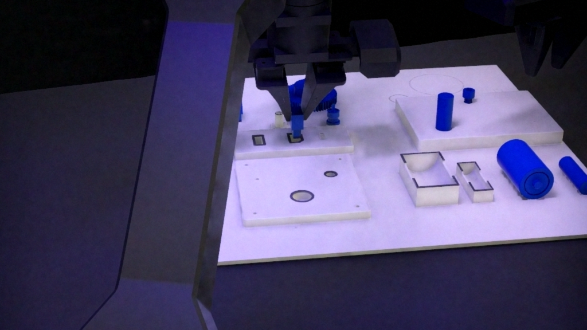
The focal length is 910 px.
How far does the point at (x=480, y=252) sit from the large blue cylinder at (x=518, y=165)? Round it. 11cm
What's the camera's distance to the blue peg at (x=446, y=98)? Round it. 90cm
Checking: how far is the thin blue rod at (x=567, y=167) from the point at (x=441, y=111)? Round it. 13cm
